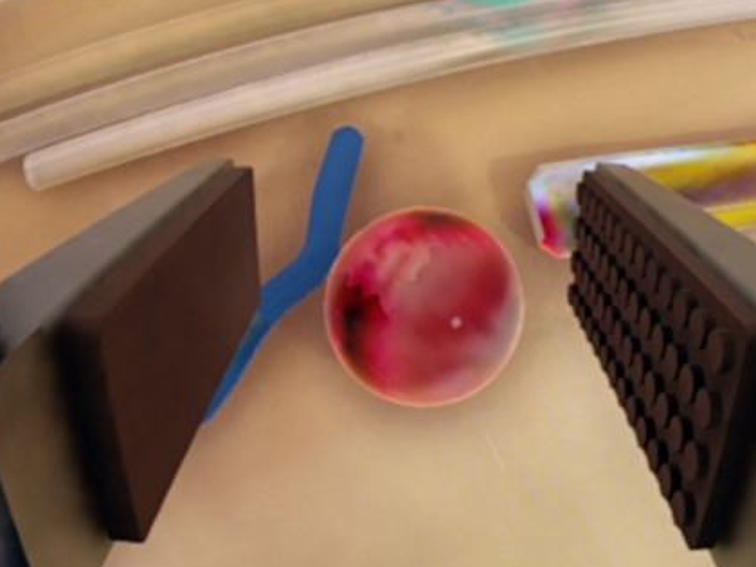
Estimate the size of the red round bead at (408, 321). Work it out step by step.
Real size ≈ 2.7 cm
Edge pixels: (354, 376), (494, 236)
Apparent size = √((494 - 354)² + (376 - 236)²) = 198 px
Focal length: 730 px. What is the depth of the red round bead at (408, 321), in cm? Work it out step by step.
Depth = focal length × real size / apparent size = 730 × 2.7 / 198 = 10.0 cm
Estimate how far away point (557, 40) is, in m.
0.131
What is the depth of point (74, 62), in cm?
12.9
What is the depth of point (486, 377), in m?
0.100
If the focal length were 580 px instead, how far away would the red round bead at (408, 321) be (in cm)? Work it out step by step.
Depth = focal length × real size / apparent size = 580 × 2.7 / 198 = 7.9 cm
